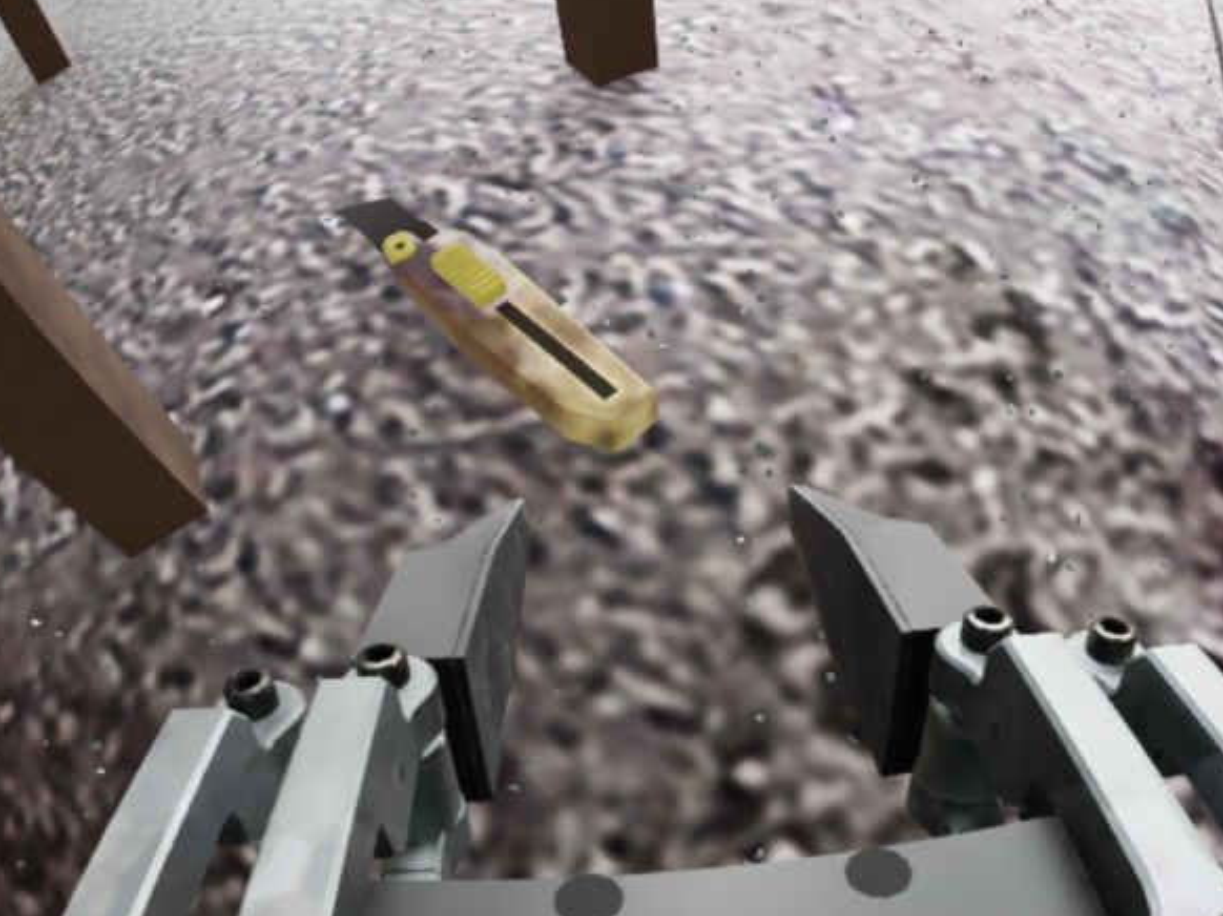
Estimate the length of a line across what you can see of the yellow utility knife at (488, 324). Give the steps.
Real size ≈ 2.7 cm
Edges: (462, 354), (528, 279)
Apparent size = sqrt((528 - 462)^2 + (354 - 279)^2) = 100 px
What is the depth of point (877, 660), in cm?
8.9
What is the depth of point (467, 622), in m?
0.086
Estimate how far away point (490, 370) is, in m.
0.207
